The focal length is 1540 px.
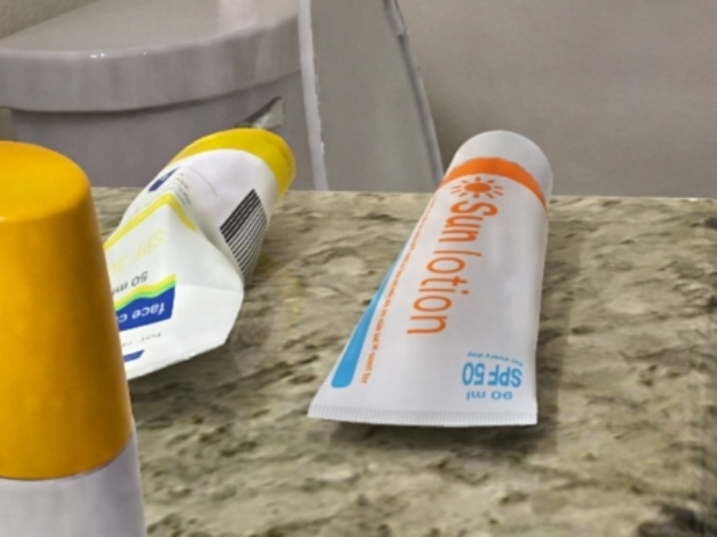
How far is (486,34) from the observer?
1679 mm

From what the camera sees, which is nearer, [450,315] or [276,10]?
[450,315]

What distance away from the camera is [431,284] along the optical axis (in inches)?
15.54

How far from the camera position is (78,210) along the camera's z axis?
15.9cm

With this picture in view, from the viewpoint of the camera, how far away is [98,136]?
109.4 cm

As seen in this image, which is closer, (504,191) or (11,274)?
(11,274)

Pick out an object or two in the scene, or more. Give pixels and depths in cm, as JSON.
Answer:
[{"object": "white lotion tube", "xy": [174, 286], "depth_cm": 40.9}, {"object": "toilet tank lid", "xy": [235, 23], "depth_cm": 113.2}]

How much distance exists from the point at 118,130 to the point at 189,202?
656mm

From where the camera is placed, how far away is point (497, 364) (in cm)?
36.5

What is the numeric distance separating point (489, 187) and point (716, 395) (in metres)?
0.096

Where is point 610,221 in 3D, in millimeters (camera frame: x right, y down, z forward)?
(84, -16, 512)

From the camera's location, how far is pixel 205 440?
370 mm

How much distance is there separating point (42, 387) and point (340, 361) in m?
0.219

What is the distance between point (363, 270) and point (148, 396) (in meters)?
0.105

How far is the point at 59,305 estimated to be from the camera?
15.7 centimetres

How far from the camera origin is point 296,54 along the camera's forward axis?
1.171 metres

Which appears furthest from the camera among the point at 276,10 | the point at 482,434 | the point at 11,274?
the point at 276,10

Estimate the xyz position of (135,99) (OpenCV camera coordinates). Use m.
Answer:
(-0.155, -0.118, 1.075)
